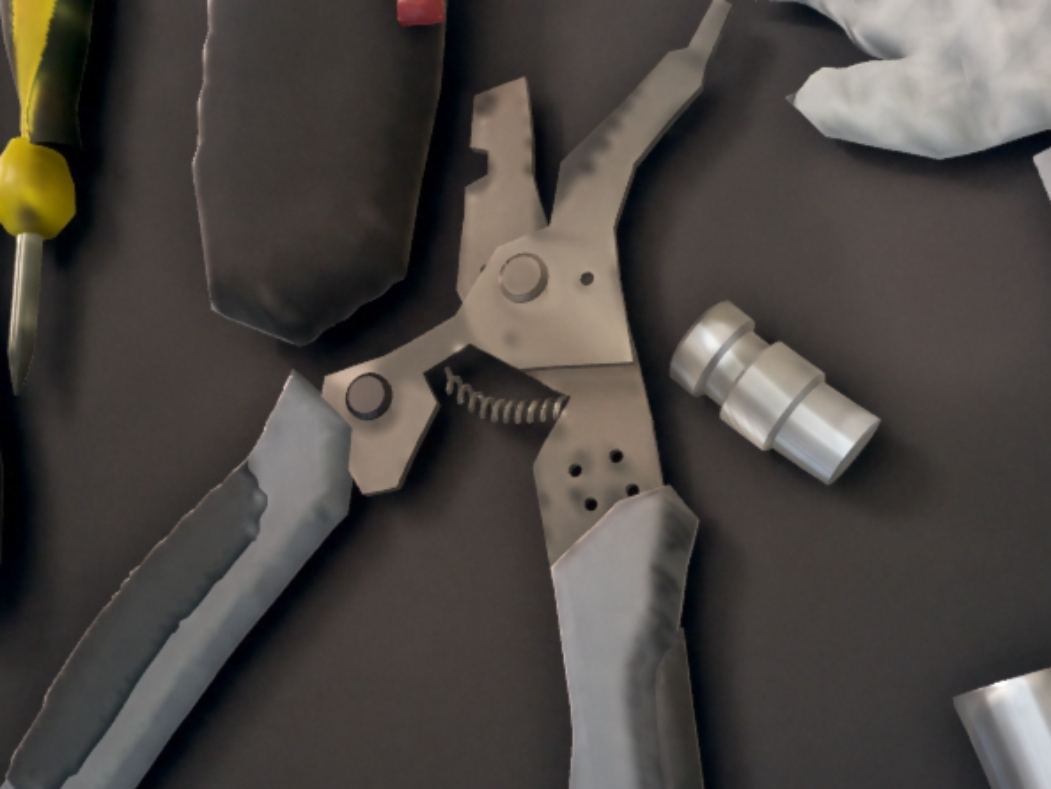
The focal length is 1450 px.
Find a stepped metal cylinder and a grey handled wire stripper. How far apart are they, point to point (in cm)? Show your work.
Stepped metal cylinder: at (782, 414), depth ≈ 24.0 cm
Grey handled wire stripper: at (261, 527), depth ≈ 26.6 cm
Gap across the image ≈ 9.2 cm
Depth gap = 26.6 - 24.0 = 2.6 cm
Straight-line distance = sqrt(gap across the image^2 + depth gap^2) = sqrt(9.2^2 + 2.6^2) = 9.6 cm
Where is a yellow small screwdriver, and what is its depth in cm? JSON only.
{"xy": [50, 43], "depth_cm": 30.1}
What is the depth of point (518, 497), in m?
0.268
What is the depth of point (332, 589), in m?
0.275
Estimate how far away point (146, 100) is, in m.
0.311
